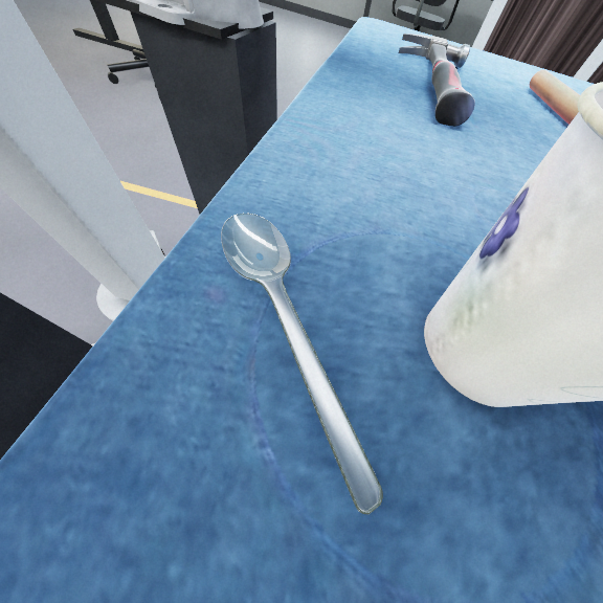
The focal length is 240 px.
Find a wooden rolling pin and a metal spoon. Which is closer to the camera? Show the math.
Wooden rolling pin: at (544, 82), depth ≈ 37.3 cm
Metal spoon: at (260, 237), depth ≈ 12.5 cm
Compare the depths: 12.5 < 37.3
Answer: metal spoon
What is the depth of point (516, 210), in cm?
6.2
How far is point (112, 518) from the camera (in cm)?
6.5
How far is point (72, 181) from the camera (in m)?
0.28
